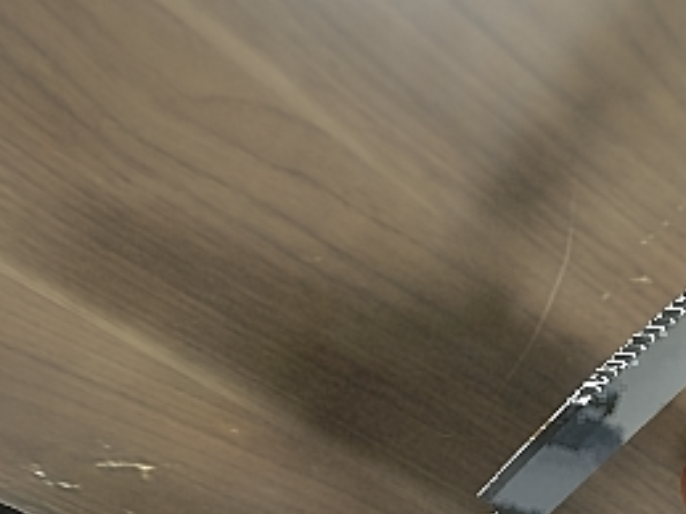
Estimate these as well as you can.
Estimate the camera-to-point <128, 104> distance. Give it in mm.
Maybe 279 millimetres.
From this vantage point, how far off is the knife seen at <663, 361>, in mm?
The knife seen at <663, 361> sits about 212 millimetres away.
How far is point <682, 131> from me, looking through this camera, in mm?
Roughly 285 millimetres.
